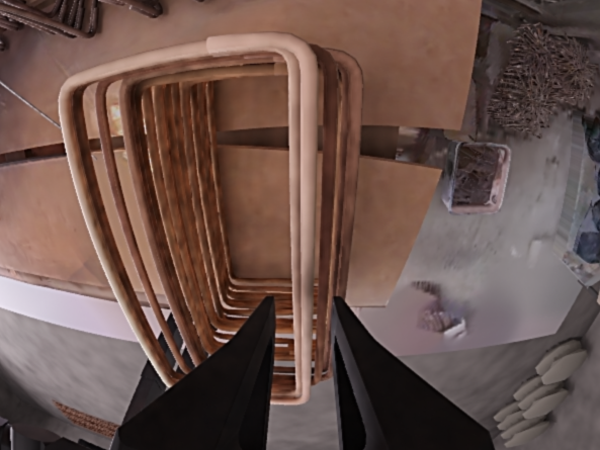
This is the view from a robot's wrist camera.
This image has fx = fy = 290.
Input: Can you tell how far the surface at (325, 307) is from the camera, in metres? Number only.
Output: 0.140
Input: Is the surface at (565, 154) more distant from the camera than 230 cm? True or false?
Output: False.
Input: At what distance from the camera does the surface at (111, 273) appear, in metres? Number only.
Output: 0.119
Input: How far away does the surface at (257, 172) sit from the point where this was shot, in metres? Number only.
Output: 0.237
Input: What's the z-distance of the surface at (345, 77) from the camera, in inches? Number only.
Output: 3.9
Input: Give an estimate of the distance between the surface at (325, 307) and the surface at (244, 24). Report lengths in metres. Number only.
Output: 0.208
